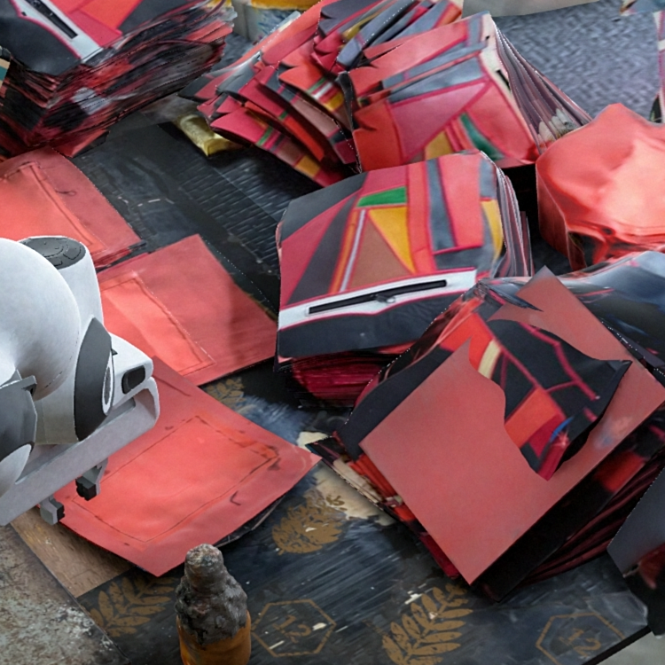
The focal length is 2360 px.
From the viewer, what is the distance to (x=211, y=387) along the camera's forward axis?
2.339 m

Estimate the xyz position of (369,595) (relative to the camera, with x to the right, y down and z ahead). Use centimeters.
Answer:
(3.3, 23.5, 211.6)

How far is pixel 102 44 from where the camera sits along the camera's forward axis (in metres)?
2.616

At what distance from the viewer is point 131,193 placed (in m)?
2.591

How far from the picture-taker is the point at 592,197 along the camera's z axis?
2458mm

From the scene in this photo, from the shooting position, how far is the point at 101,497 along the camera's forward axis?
2218 millimetres

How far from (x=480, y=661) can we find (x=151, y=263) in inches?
25.47

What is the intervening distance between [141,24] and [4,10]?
6.23 inches

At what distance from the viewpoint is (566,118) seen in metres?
2.542

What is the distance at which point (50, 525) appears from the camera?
2.213m

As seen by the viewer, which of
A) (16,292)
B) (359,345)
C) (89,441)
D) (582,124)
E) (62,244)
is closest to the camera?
(16,292)

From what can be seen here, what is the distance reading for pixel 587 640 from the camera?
2068 mm

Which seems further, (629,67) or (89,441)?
(629,67)

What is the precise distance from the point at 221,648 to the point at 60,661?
14.6cm

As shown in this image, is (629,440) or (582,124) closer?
(629,440)

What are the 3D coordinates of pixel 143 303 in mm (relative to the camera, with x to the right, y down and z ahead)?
(-195, -30, 2434)

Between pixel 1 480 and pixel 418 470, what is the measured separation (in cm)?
70.5
